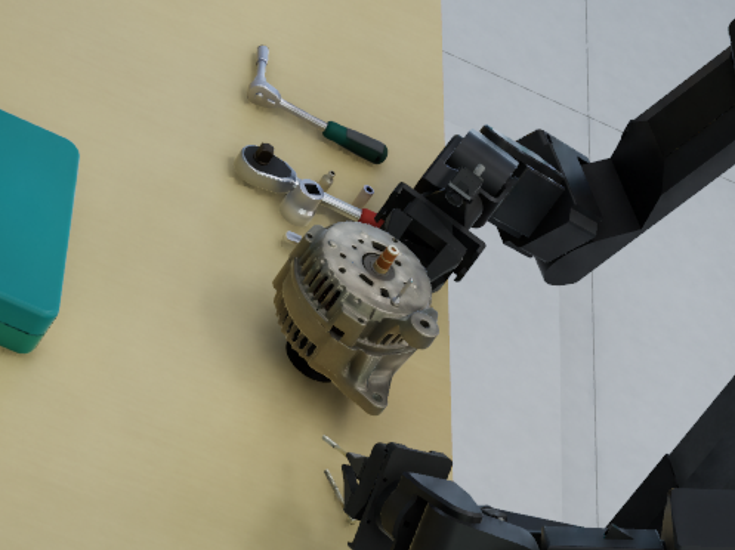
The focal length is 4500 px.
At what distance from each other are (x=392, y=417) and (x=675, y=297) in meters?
1.76

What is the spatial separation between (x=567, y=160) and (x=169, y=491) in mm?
754

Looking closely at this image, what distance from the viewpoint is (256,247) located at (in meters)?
4.24

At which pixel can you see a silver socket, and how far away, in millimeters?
(303, 195), 4275 millimeters

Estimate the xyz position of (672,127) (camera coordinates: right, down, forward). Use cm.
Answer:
(30.1, -14.6, 445.7)

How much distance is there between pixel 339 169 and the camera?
439.5cm

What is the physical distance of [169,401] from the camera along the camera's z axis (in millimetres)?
4023

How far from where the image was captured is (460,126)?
5.91 m

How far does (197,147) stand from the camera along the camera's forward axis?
4.30m

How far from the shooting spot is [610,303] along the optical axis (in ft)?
19.03

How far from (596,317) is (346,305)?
1741 mm

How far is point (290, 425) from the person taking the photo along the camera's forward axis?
408.6cm

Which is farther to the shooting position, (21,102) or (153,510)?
(21,102)

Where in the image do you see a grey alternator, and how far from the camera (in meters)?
(361, 385), 4.082 meters

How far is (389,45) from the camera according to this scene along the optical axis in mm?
4586

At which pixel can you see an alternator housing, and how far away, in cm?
[361,314], 405.5 cm

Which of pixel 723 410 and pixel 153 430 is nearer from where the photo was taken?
pixel 153 430

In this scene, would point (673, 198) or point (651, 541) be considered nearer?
point (651, 541)

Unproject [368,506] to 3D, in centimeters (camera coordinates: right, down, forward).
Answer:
(0.1, 20.0, 388.7)

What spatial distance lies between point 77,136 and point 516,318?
5.042 ft
